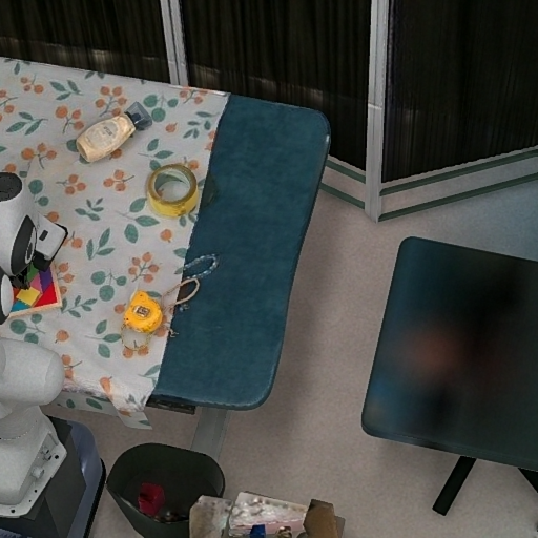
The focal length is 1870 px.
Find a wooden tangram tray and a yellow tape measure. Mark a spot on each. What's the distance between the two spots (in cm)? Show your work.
Wooden tangram tray: at (27, 311), depth ≈ 370.6 cm
Yellow tape measure: at (147, 310), depth ≈ 365.5 cm
Gap in the image plane ≈ 24.1 cm
Depth gap = 370.6 - 365.5 = 5.1 cm
Straight-line distance = √(gap in the image plane² + depth gap²) = √(24.1² + 5.1²) = 24.6 cm
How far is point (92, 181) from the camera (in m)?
3.856
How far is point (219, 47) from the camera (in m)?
4.382
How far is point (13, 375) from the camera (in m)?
3.226
